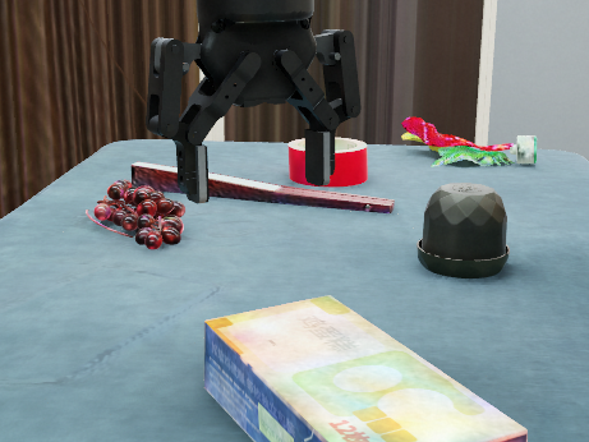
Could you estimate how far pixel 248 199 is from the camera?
3.389 feet

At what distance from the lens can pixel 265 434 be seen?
1.629ft

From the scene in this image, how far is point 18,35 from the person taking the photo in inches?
50.18

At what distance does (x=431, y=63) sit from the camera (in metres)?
1.703

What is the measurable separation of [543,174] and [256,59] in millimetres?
718

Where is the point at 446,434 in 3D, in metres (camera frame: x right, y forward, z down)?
(0.072, 0.428, 0.102)

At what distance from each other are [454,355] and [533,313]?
11.1 cm

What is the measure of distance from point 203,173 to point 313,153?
0.089m

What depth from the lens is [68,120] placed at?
54.43 inches

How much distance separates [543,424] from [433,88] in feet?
4.069

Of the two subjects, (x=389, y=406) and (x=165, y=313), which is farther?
(x=165, y=313)

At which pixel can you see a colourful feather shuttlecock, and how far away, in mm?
(524, 151), 1212 mm

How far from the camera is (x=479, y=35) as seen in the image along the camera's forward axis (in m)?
1.714

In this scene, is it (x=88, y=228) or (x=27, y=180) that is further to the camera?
(x=27, y=180)

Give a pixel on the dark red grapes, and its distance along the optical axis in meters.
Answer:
(155,207), 0.892 meters

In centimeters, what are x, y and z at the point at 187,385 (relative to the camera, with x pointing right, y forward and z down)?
(-7.1, 58.4, 10.8)

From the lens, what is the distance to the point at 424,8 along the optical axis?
65.86 inches

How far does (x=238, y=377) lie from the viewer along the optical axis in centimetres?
52.0

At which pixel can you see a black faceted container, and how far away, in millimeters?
(456, 235), 777 millimeters

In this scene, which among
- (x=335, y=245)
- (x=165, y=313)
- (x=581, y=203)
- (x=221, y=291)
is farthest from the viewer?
(x=581, y=203)
